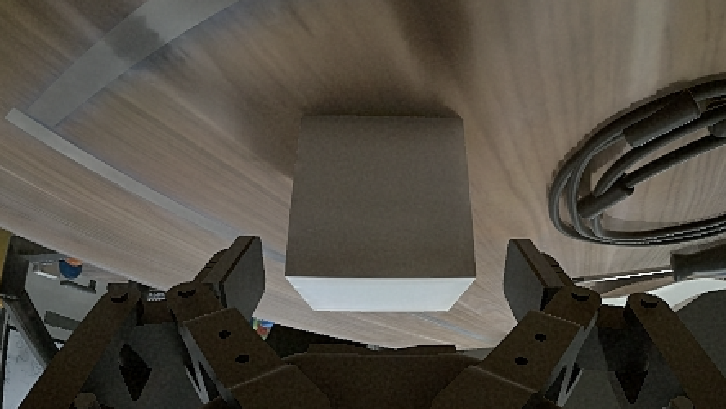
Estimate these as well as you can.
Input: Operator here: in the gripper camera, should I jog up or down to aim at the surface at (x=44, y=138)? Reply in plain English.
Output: To face the surface at (x=44, y=138) head-on, the arm should shift in its camera frame up.
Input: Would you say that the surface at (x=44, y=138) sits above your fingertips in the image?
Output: Yes.
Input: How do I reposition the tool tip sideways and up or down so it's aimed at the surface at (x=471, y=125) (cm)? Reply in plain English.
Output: The planar move that aligns the end effector with the surface at (x=471, y=125) is 3.6 centimeters to the right and 4.2 centimeters up.
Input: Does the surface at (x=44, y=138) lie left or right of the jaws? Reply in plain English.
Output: Compared with the jaws, the surface at (x=44, y=138) is off to the left.
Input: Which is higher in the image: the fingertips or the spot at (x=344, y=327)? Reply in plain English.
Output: The fingertips are higher in the image.
